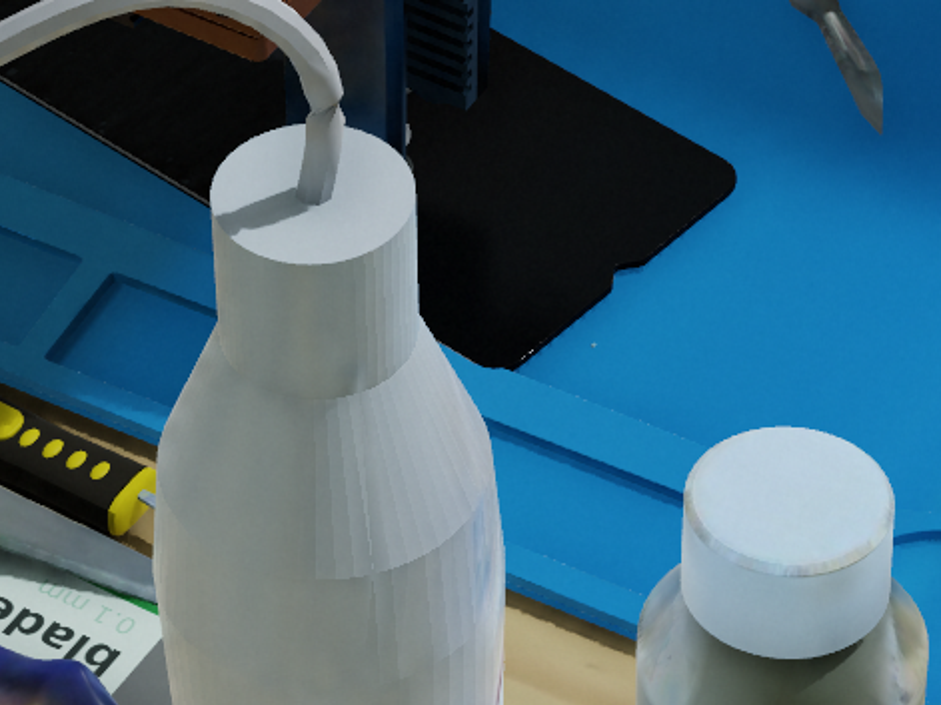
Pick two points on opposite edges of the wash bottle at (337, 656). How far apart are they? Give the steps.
True size: about 5.7 cm
Endpoints: (166, 662), (503, 651)
Size in the image = sqrt((503 - 166)^2 + (662 - 651)^2) = 337 px
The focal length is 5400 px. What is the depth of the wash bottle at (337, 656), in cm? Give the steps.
Distance = focal length * true size / size in the image = 5400 * 5.7 / 337 = 91.3 cm
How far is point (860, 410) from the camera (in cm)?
105.1
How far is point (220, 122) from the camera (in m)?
1.115
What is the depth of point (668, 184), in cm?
109.3
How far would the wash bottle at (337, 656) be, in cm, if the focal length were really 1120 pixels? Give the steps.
Distance = focal length * true size / size in the image = 1120 * 5.7 / 337 = 18.9 cm
